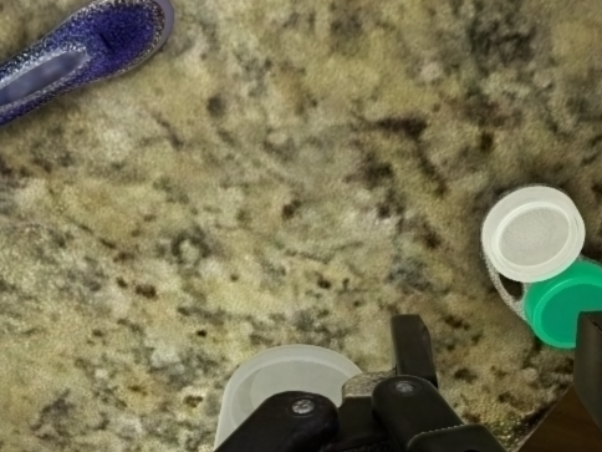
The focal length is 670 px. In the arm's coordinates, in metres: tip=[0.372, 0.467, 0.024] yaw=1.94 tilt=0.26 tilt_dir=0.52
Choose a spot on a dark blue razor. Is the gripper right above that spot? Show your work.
Dark blue razor: pixel (115, 47)
Going straight down, the gripper lands at: (450, 223)
Offset right in the image ≈ -0.094 m
Offset up in the image ≈ 0.063 m
Image right, in the arm's axes = (cos(yaw), sin(yaw)) = (cos(1.94), sin(1.94)) = (-0.361, 0.933)
Image up, in the arm's axes = (-sin(yaw), cos(yaw)) = (-0.933, -0.361)
Move = offset right × image right + offset up × image up = -0.094 × (-0.361, 0.933) + 0.063 × (-0.933, -0.361) = (-0.025, -0.110) m
Goal = tip + move = (0.372, 0.467) + (-0.025, -0.110) = (0.347, 0.357) m
Length of the move = √((-0.025)² + (-0.110)²) = 0.113 m
Lined up (within 0.02 m)? 0.113 ≥ 0.02, so no
